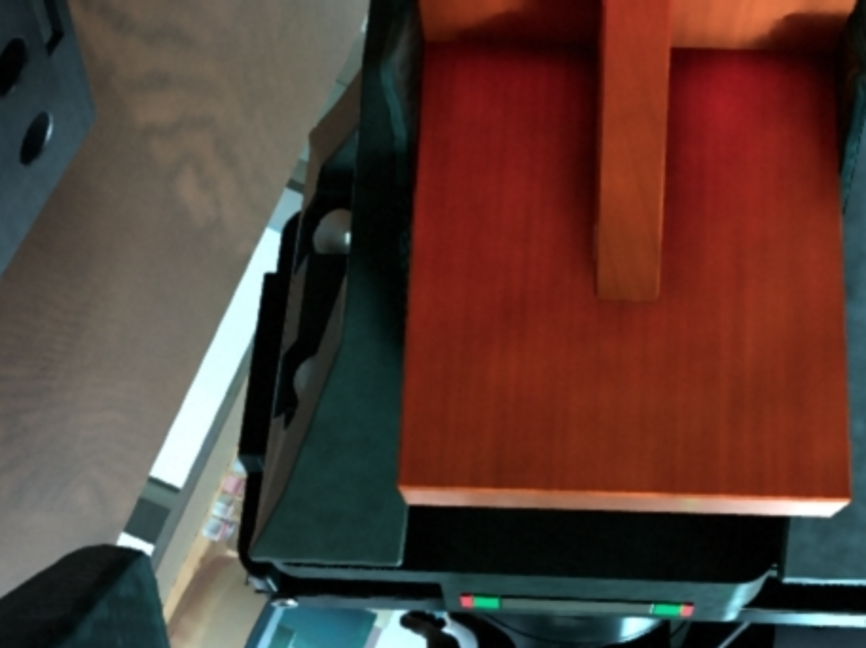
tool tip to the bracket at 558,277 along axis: 34 mm
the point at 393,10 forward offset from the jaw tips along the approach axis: 49 mm
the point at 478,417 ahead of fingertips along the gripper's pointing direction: 24 mm
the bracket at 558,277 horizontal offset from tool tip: Right 2 mm
